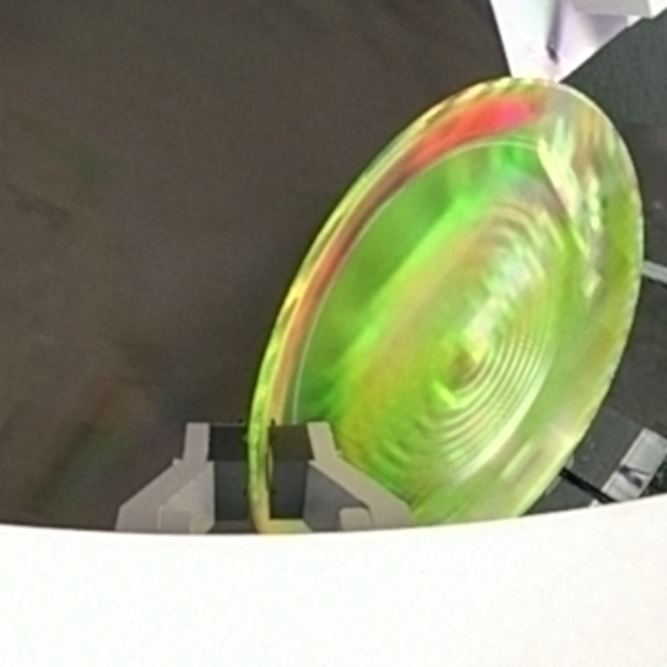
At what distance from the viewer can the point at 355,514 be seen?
0.11 meters

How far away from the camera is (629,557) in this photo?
0.09m

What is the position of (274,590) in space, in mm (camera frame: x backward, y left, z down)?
(-78, 7, 37)

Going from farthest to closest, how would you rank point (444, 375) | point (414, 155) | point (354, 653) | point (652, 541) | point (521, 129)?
point (444, 375) > point (521, 129) > point (414, 155) > point (652, 541) > point (354, 653)

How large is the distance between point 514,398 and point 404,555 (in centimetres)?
15.9

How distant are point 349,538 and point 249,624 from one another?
24 millimetres

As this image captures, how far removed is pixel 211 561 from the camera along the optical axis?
0.266ft

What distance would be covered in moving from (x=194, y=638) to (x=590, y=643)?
57mm

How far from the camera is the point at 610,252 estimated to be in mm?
220

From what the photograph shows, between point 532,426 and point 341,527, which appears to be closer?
point 341,527

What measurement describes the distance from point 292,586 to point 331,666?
0.01 meters

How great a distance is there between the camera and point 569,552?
8.9 centimetres

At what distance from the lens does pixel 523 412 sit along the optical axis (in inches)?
9.54

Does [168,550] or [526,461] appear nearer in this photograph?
[168,550]

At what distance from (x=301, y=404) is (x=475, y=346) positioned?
0.237ft

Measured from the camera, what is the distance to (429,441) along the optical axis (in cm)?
20.8

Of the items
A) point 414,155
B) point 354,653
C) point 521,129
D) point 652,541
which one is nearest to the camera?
point 354,653

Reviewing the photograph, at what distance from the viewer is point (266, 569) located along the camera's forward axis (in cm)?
8.1

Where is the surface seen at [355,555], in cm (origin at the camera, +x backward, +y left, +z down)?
(-8.6, -0.4, 3.4)

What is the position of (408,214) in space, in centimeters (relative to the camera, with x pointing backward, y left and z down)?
(-15.8, -2.1, -3.3)

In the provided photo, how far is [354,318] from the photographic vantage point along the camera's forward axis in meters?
0.16
